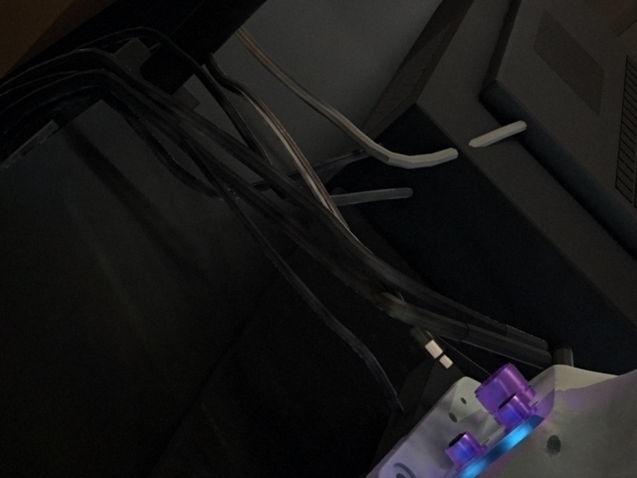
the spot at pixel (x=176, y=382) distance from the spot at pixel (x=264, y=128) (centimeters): 28.5
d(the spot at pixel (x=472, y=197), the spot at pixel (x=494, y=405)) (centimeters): 26.3
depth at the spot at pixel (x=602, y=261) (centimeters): 101.2
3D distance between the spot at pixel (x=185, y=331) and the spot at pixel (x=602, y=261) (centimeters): 34.7
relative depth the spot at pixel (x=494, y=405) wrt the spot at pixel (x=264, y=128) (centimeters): -25.9
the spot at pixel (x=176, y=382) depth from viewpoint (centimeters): 73.7
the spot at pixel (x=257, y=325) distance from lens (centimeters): 80.1
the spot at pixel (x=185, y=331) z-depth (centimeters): 77.0
